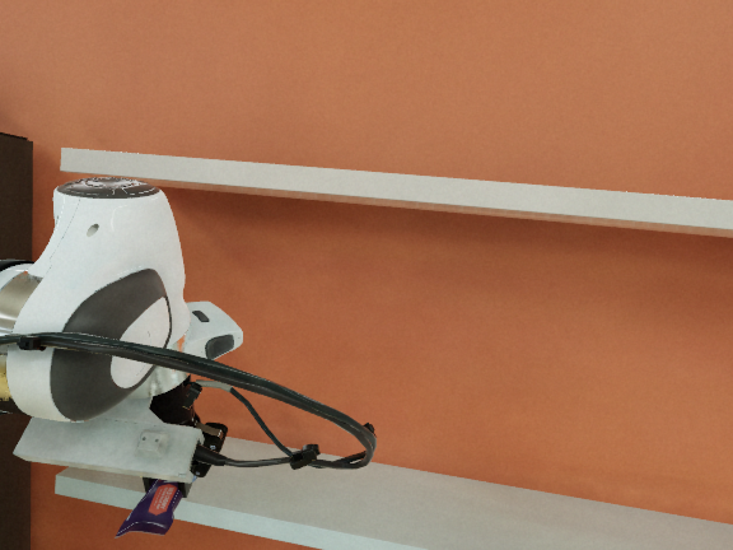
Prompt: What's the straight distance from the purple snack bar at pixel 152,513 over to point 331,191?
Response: 15.2 in

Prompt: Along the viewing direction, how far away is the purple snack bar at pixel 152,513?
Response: It's about 18.6 in away.

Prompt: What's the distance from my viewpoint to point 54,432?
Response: I'd say 13.9 in.

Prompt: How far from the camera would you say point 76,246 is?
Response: Maybe 11.4 in.

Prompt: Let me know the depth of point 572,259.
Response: Point 572,259 sits about 27.8 in away.

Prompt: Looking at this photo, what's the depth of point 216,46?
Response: 28.7 in or so.

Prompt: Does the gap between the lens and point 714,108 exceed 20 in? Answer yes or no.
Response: Yes.

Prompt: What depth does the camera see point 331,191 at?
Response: Approximately 20.9 in.

